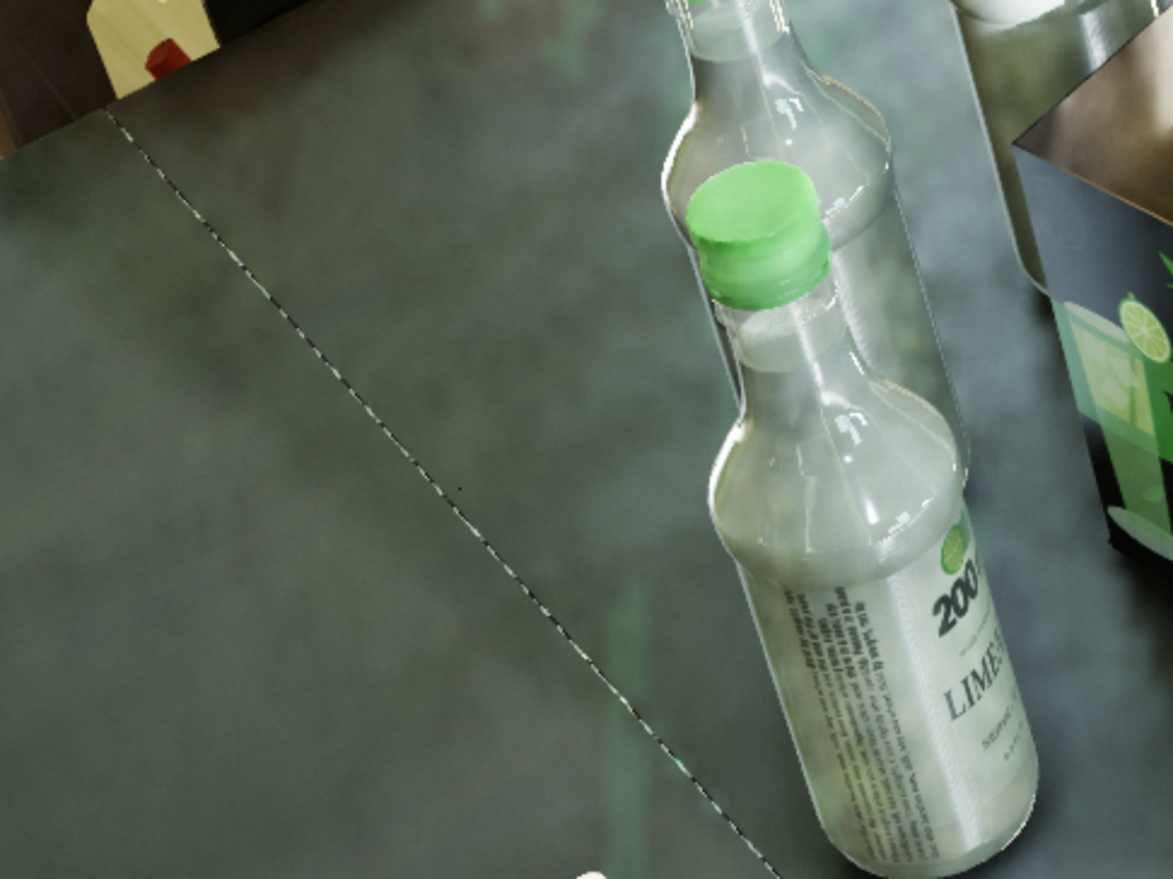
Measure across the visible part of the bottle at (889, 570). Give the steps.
Real span: about 4.7 cm
Opposite edges: (750, 613), (977, 543)
Apparent span = sqrt((977 - 750)^2 + (613 - 543)^2) = 238 px
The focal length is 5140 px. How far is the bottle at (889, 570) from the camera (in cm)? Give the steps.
Depth = focal length * real span / apparent span = 5140 * 4.7 / 238 = 101.5 cm
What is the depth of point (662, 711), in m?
1.125
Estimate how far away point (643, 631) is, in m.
1.147
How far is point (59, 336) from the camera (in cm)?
129.0
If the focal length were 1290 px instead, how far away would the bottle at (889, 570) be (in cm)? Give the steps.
Depth = focal length * real span / apparent span = 1290 * 4.7 / 238 = 25.5 cm
